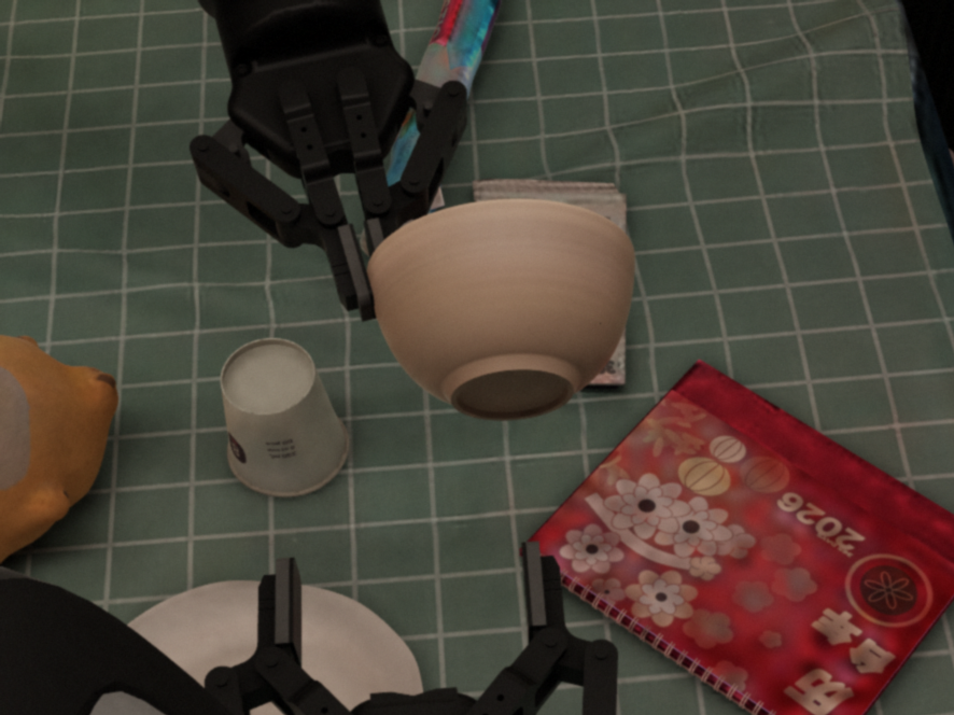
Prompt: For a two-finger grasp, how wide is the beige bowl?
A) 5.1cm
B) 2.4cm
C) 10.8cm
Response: C)

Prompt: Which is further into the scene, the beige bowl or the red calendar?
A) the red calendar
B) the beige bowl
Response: A)

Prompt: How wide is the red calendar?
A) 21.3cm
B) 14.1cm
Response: A)

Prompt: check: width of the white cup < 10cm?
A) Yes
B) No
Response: A)

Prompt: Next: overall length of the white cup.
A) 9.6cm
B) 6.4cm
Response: A)

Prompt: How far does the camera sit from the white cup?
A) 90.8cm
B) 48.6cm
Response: A)

